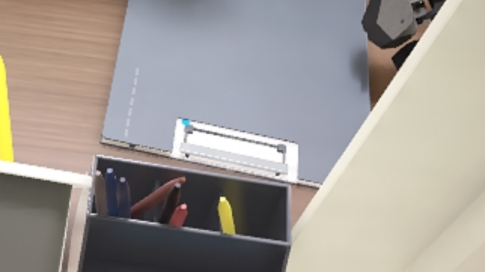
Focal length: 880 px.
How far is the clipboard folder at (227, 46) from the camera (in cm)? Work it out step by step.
Real size ≈ 23.9 cm
Opposite edges: (123, 26), (368, 75)
Apparent size = √((368 − 123)² + (75 − 26)²) = 250 px
Depth = focal length × real size / apparent size = 880 × 23.9 / 250 = 84.1 cm
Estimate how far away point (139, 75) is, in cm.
79.7
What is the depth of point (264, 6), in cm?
87.9
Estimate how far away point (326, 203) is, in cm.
52.6
